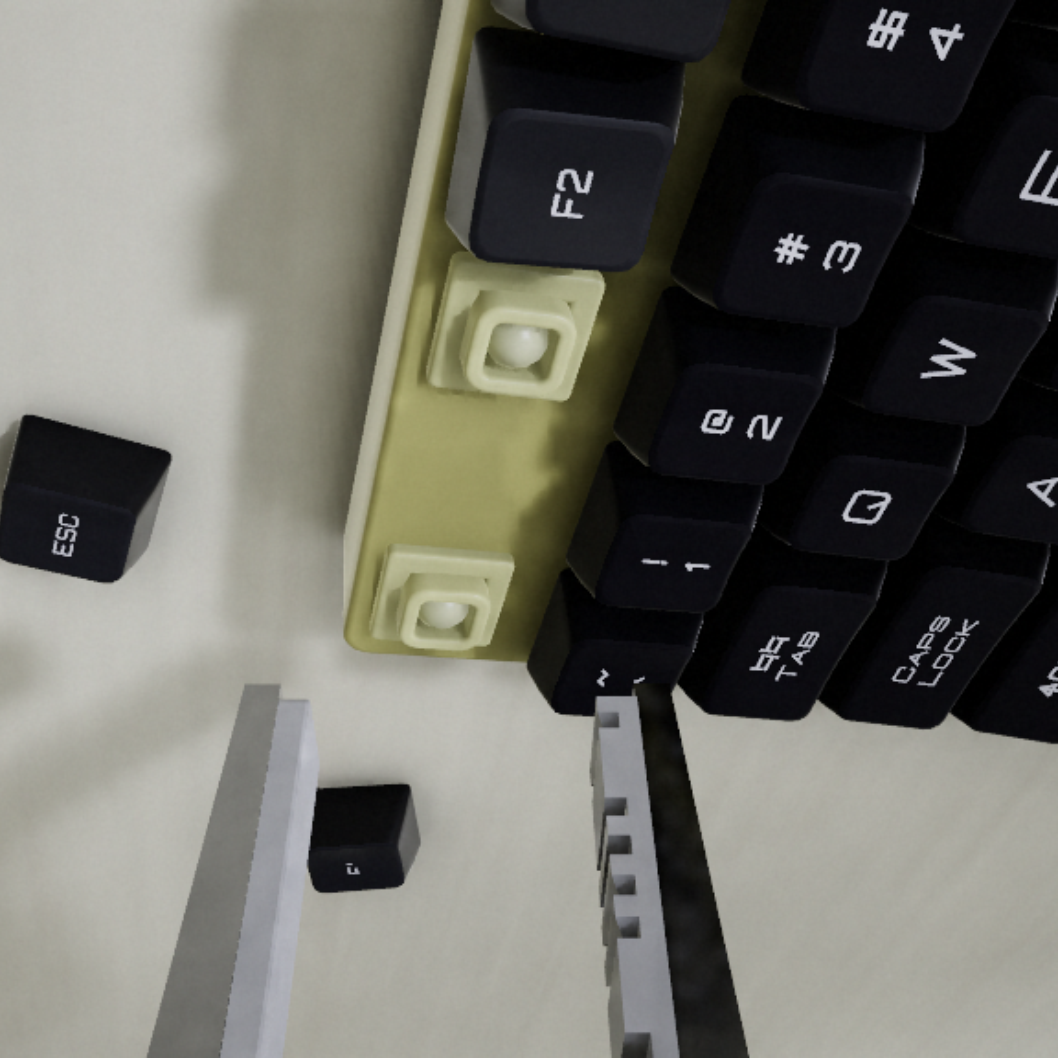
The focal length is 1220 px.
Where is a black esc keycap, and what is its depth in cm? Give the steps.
Position in the image: (57, 471)
Endpoints: (5, 484), (154, 524)
Span in pixels = √((154 - 5)² + (524 - 484)²) = 154 px
Physical span ≈ 1.9 cm
Distance from the camera = focal length · physical span / span in pixels = 1220 · 1.9 / 154 = 15.1 cm
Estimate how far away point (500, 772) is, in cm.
19.9
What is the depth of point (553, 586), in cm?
14.5
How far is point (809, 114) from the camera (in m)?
0.104
